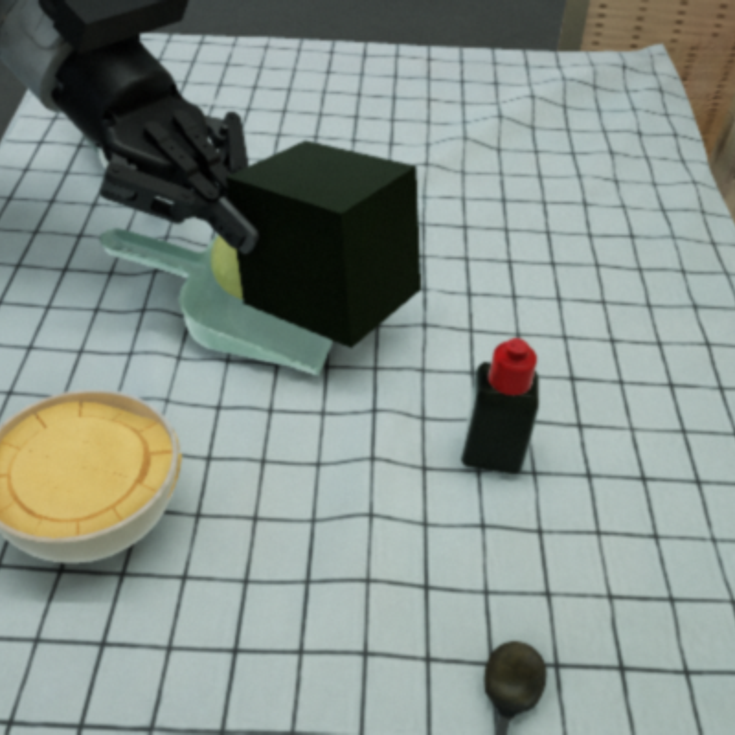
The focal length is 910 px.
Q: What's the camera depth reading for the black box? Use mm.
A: 590 mm.
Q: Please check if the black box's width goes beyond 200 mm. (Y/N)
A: N.
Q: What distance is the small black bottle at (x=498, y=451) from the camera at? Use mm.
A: 605 mm.
